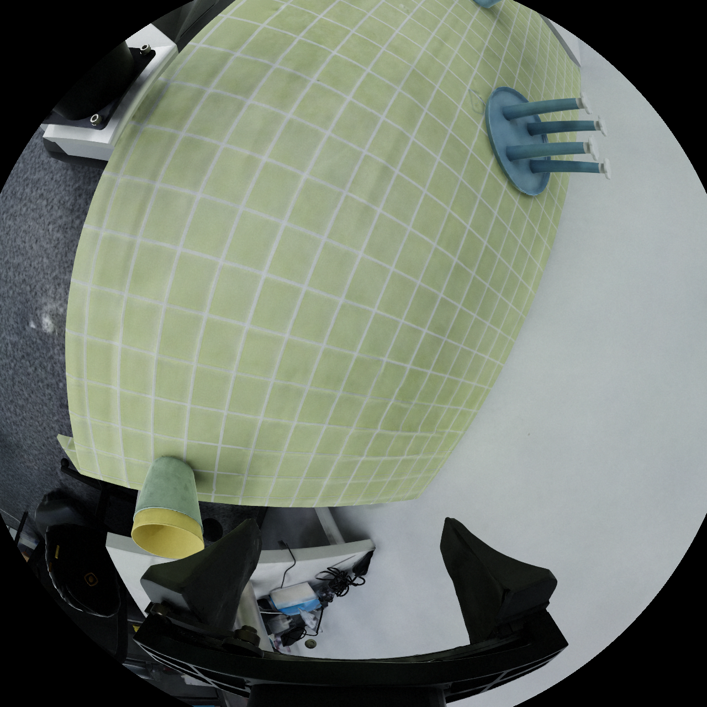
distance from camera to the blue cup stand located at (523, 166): 28.0 centimeters
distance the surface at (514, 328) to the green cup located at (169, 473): 53.8 centimeters
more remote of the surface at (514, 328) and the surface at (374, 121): the surface at (514, 328)
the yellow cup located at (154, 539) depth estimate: 17.7 centimeters
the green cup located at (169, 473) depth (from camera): 21.3 centimeters
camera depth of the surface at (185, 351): 21.2 centimeters
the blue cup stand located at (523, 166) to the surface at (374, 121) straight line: 26.4 centimeters
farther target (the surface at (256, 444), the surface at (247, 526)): the surface at (256, 444)
